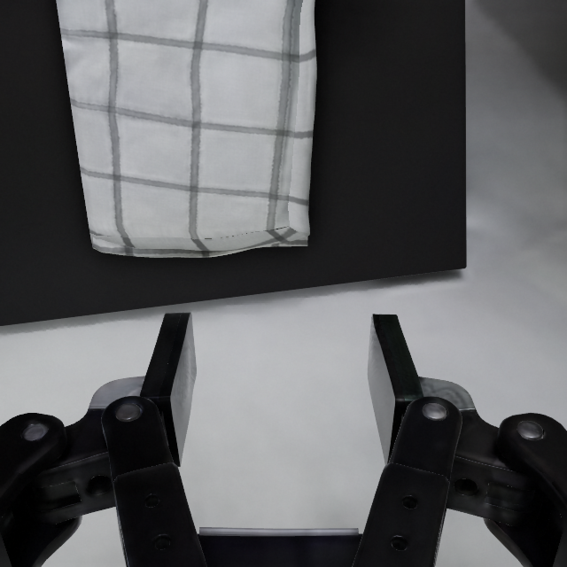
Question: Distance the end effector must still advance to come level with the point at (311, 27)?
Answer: about 5.1 inches

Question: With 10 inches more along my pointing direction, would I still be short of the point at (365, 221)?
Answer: no

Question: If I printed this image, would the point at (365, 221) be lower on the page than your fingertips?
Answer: no

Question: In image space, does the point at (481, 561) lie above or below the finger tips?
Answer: below

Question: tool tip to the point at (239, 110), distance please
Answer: about 5.2 inches

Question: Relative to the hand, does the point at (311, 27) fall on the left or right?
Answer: right

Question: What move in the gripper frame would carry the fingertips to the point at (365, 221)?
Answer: right: 1.6 inches, down: 1.3 inches, forward: 5.8 inches

